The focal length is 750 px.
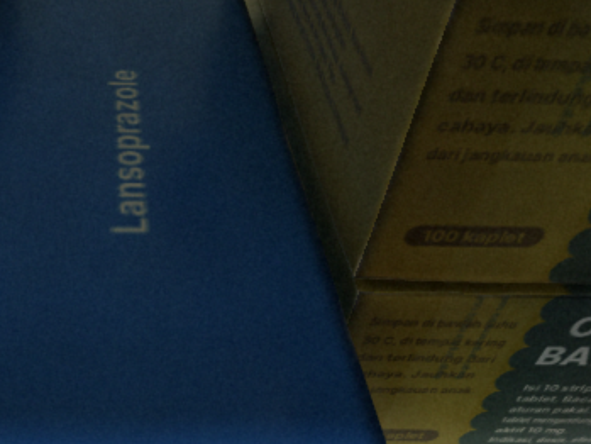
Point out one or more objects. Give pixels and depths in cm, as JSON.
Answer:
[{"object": "blue box", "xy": [83, 329], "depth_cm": 12.6}]

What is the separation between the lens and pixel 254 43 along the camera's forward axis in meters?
0.214

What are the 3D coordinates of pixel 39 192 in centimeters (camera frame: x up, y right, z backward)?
(0.7, -5.4, -15.1)

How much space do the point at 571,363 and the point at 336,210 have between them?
5.8 centimetres

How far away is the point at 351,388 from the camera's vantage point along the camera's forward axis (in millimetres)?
128

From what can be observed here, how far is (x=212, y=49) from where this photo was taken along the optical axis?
0.683 ft

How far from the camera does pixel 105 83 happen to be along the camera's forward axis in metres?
0.188

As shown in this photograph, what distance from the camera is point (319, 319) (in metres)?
0.138

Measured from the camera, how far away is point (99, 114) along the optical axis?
0.581 feet

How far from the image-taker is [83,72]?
0.190m

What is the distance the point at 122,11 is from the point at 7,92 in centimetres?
5.4

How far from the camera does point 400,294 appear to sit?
150mm

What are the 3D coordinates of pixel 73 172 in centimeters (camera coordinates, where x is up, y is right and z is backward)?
(1.1, -4.8, -15.8)

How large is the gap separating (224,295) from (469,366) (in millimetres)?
59
